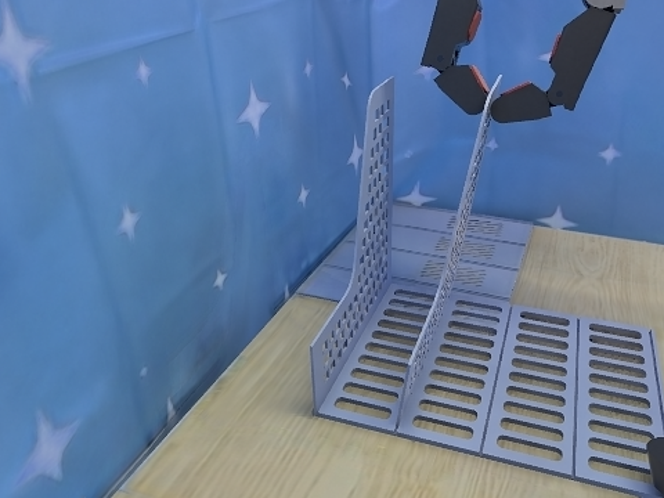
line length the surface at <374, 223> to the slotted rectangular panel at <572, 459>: 31.3 cm
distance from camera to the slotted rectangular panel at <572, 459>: 50.6 cm
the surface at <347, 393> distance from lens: 59.4 cm
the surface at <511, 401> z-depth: 57.3 cm
